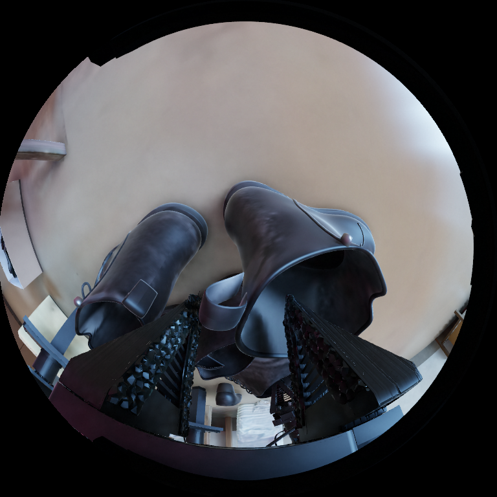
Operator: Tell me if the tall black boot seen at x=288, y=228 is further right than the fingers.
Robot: Yes.
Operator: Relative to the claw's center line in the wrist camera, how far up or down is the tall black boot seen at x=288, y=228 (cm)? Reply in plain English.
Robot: The gripper-frame vertical offset from the gripper line to the tall black boot seen at x=288, y=228 comes out to 3.8 centimeters up.
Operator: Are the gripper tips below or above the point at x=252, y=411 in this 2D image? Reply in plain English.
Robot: In the 2D image, the gripper tips are above the point at x=252, y=411.
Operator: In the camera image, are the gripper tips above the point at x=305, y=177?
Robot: No.
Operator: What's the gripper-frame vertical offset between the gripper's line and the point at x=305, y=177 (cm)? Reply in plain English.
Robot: Measured in the wrist cam image, the point at x=305, y=177's vertical distance from the end effector's aim line is 6.8 centimeters up.
